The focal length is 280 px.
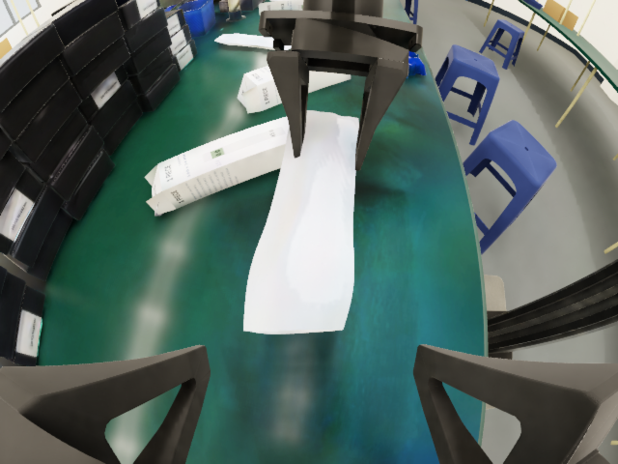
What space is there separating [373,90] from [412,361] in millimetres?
218

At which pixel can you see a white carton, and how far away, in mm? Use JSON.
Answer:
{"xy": [176, 192], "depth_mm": 260}

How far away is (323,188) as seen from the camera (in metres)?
0.167

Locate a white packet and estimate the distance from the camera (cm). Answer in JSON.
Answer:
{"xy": [318, 246], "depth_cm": 14.4}

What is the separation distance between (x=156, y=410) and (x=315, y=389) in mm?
149

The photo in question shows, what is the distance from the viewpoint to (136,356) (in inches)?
8.30

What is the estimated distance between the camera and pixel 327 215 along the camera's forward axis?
15.6cm

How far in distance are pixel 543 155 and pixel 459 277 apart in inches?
37.96

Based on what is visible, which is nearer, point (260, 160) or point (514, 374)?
point (514, 374)

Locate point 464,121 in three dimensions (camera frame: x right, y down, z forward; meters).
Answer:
(0.866, -0.614, 1.279)

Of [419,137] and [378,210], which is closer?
[378,210]

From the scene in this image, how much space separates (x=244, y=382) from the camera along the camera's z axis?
20.7cm

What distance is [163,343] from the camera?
21.9cm

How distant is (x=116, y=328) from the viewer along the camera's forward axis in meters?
0.221

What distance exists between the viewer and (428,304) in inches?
9.43

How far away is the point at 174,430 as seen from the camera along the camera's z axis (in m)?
0.065

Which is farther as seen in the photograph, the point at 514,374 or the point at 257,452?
the point at 257,452

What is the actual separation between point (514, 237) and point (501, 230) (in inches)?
12.75

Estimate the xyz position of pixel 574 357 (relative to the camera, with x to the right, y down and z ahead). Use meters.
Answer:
(1.307, 0.616, 0.805)
